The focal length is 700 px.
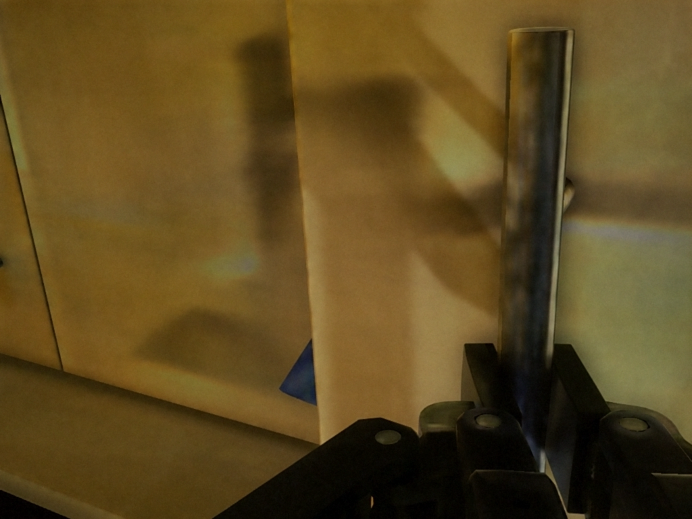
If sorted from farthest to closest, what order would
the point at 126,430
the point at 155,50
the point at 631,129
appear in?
the point at 126,430 → the point at 155,50 → the point at 631,129

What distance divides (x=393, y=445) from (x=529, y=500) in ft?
0.090

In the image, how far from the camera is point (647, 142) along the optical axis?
5.89 inches

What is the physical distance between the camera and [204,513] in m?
0.380

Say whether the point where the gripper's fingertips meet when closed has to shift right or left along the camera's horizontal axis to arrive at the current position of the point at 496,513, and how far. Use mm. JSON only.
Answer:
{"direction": "left", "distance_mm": 21}

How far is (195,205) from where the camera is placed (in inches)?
15.69

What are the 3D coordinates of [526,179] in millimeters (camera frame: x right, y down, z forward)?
(34, -15, 133)

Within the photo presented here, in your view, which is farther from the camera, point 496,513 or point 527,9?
point 527,9

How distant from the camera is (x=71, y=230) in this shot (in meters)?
0.457

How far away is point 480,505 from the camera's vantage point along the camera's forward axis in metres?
0.095

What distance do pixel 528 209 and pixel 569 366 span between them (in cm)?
3.9

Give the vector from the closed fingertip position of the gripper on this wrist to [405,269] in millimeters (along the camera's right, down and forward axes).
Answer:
(-24, -27, 20)

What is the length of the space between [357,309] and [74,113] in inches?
11.47

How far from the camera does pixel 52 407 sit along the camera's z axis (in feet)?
1.592

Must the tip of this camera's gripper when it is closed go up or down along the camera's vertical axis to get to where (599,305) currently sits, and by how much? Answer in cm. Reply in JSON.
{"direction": "up", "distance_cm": 1.8}

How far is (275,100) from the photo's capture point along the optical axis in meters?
0.349

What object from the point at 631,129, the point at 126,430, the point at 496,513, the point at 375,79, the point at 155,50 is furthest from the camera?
the point at 126,430

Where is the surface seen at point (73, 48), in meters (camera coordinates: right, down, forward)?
(-0.157, -0.121, 0.400)

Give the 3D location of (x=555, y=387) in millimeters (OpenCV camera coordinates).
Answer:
(45, 28, 150)

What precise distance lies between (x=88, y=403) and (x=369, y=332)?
0.351 metres

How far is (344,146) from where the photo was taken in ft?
0.605

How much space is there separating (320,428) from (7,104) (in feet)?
1.108

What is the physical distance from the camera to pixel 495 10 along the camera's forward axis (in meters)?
0.154

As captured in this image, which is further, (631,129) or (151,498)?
(151,498)

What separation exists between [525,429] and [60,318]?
420 millimetres

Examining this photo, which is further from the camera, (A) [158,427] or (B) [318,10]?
(A) [158,427]

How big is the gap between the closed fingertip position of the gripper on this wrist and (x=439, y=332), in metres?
0.028
